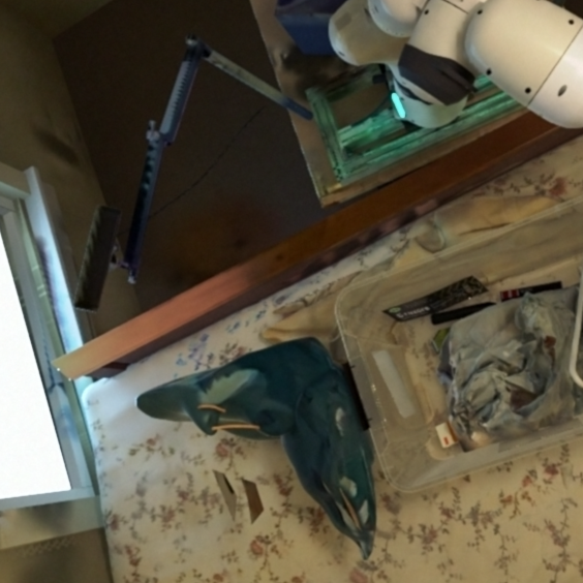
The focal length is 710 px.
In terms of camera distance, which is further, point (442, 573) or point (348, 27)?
point (442, 573)

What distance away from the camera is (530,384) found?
1.286 m

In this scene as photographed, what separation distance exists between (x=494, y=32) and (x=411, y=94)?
61.1 centimetres

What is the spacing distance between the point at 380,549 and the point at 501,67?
104.9 cm

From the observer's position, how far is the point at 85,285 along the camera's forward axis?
3.836 ft

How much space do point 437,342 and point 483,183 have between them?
370 mm

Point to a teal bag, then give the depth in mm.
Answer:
(320, 399), 1285 mm

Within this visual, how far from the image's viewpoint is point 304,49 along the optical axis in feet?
5.513

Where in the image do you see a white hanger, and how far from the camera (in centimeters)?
(577, 335), 114.1 centimeters

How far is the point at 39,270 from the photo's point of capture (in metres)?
2.170

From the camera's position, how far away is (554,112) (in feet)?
2.580

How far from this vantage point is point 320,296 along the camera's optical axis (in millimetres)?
1586

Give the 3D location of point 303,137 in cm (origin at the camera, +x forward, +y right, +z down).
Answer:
(166.9, 2.9, -36.2)

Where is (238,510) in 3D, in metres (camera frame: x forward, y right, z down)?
(1.597, -0.120, 0.494)

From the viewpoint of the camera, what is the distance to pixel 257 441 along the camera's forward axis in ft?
5.248

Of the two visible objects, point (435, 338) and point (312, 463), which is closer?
point (312, 463)

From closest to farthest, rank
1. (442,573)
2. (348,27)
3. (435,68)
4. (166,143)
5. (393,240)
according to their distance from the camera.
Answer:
(435,68)
(348,27)
(166,143)
(442,573)
(393,240)

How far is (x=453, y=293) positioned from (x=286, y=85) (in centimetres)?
66.7

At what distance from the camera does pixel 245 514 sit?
5.207 feet
